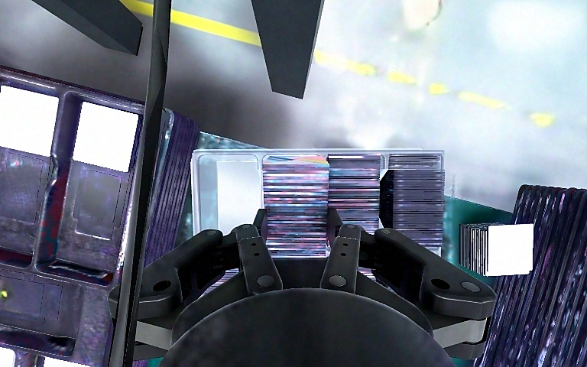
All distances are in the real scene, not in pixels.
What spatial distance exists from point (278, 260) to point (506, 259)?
0.26 metres

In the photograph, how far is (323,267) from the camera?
0.10 metres

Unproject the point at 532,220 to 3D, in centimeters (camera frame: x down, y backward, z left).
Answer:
(4.0, -24.5, -25.7)

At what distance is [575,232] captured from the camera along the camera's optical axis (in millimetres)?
207

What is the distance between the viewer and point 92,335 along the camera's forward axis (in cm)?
18.4

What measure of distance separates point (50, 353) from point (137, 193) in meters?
0.23

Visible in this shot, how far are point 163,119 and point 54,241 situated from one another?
138mm

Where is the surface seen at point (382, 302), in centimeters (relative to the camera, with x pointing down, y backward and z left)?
(4.1, -7.9, -3.1)

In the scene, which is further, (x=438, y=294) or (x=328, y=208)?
(x=328, y=208)

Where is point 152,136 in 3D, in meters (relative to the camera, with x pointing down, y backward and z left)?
(-0.016, -0.078, 0.048)

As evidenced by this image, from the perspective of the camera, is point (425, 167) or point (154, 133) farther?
point (425, 167)

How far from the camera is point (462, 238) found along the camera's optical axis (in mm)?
261

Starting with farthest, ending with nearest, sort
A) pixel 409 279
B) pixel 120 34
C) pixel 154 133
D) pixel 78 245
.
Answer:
pixel 120 34 > pixel 78 245 > pixel 409 279 > pixel 154 133

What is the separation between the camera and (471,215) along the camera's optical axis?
265 millimetres

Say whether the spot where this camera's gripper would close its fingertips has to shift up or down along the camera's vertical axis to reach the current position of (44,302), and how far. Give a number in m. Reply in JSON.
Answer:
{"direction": "down", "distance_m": 0.074}

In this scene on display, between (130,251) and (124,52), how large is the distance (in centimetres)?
118.8

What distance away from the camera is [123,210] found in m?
0.19

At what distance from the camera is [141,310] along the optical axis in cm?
7.9

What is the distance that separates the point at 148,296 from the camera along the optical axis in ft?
0.26

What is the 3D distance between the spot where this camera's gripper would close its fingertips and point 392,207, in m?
0.10

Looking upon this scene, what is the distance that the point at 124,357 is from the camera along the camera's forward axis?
0.06 m

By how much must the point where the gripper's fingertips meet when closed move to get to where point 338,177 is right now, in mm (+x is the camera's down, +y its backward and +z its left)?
(-33, -30, -39)

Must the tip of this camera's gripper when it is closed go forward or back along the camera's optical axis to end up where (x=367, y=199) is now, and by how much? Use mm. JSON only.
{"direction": "forward", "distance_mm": 31}

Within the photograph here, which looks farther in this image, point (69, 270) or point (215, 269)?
point (69, 270)

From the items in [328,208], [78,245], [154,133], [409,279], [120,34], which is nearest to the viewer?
[154,133]

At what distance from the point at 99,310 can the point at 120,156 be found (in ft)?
0.41

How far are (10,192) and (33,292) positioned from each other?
3.41 inches
